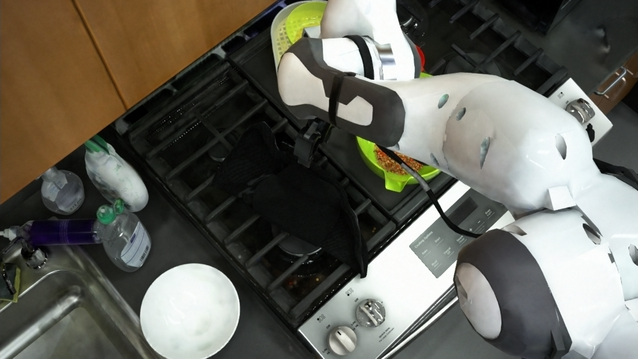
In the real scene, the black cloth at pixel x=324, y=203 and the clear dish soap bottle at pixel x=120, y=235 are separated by thirty-six centimetres, point to point.
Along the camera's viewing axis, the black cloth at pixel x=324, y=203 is one hundred twenty-nine centimetres out.
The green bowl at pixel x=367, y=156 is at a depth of one hundred twenty-seven centimetres.
